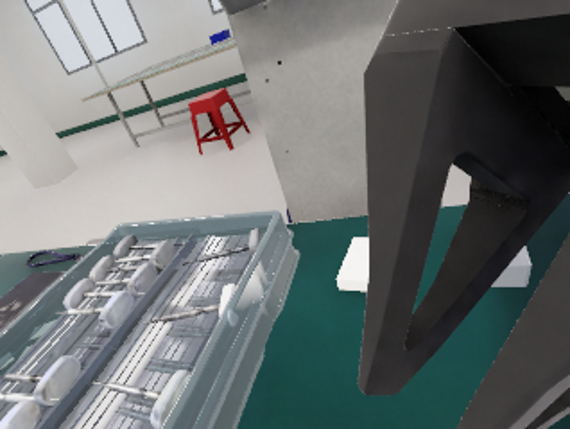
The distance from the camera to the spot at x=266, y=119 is 0.409 metres.
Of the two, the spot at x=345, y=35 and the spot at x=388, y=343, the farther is the spot at x=345, y=35.
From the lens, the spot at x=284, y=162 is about 0.431 metres away.
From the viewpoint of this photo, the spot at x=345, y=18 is 0.345 metres away.
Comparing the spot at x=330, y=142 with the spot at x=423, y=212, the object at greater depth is the spot at x=330, y=142.
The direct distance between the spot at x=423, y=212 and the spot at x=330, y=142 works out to 0.341 metres.
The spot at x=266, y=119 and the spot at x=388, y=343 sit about 0.357 metres from each other.
